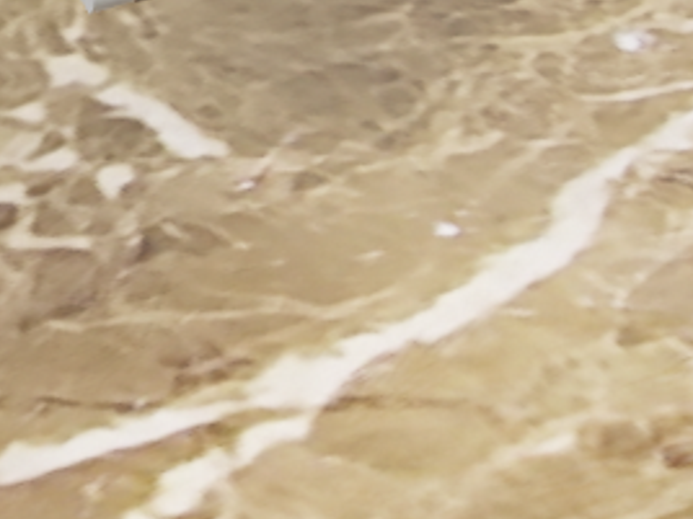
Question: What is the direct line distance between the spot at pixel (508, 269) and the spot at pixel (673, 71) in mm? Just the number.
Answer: 53

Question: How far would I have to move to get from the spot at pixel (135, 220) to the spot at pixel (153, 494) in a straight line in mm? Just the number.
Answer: 59

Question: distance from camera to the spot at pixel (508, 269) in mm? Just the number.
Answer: 426

